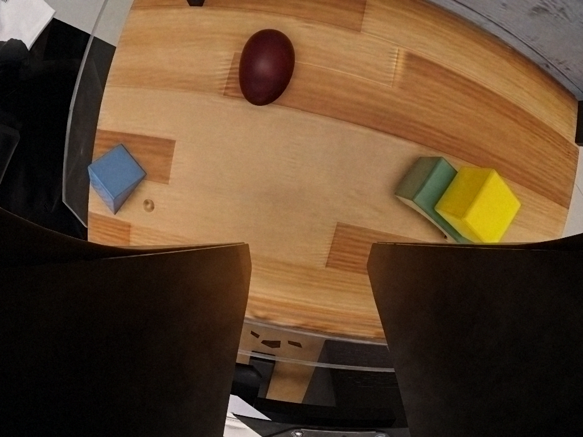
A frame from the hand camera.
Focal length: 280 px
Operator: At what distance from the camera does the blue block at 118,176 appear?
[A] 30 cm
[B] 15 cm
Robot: [B] 15 cm
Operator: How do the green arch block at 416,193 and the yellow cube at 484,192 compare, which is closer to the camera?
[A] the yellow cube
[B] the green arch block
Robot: [A] the yellow cube
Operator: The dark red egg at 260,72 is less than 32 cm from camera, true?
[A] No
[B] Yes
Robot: [B] Yes
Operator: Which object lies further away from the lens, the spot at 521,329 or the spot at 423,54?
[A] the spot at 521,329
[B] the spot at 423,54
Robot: [B] the spot at 423,54
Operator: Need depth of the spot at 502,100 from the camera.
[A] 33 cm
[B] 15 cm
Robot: [B] 15 cm
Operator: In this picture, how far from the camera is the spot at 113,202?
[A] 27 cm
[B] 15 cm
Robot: [B] 15 cm
